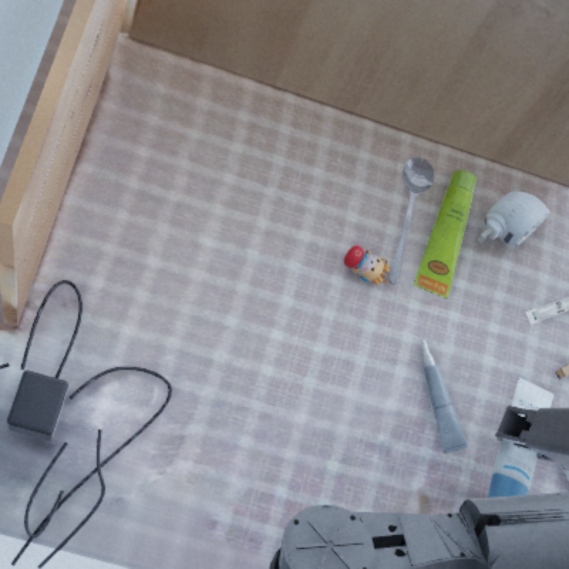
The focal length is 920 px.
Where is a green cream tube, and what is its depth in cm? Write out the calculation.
Location: (444, 243)
Opposite edges: (430, 291), (464, 189)
Size in pixels = √((464 - 430)² + (291 - 189)²) = 108 px
Physical size ≈ 12.6 cm
Depth = focal length × physical size / size in pixels = 920 × 12.6 / 108 = 107.3 cm
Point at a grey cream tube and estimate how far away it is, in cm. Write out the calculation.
Location: (451, 428)
Opposite edges: (434, 364), (456, 450)
Size in pixels = √((456 - 434)² + (450 - 364)²) = 89 px
Physical size ≈ 9.5 cm
Depth = focal length × physical size / size in pixels = 920 × 9.5 / 89 = 98.2 cm
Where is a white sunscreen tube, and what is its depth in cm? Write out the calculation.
Location: (522, 465)
Opposite edges: (496, 457), (533, 471)
Size in pixels = √((533 - 496)² + (471 - 457)²) = 40 px
Physical size ≈ 4.0 cm
Depth = focal length × physical size / size in pixels = 920 × 4.0 / 40 = 92.0 cm
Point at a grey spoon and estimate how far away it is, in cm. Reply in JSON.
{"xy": [420, 178], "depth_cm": 108.3}
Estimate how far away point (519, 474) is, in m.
0.935
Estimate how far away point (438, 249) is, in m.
1.048
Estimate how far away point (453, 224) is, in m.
1.054
